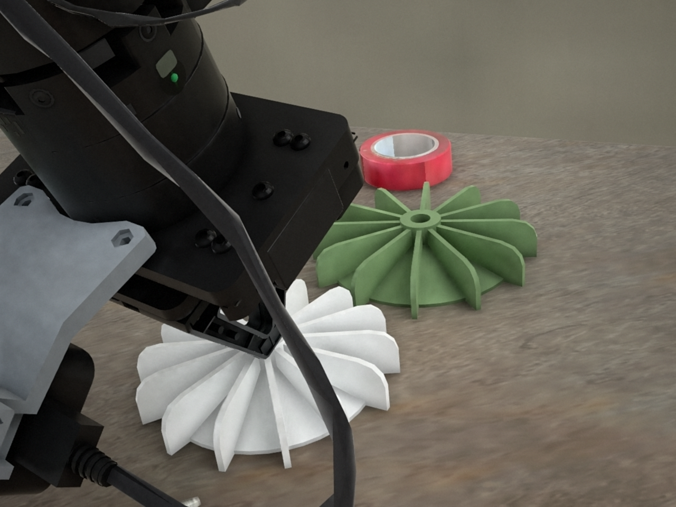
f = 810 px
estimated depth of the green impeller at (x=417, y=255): 37 cm
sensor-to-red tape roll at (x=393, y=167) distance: 47 cm
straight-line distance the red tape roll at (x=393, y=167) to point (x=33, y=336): 30 cm
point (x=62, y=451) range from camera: 20 cm
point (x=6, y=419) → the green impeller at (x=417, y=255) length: 22 cm
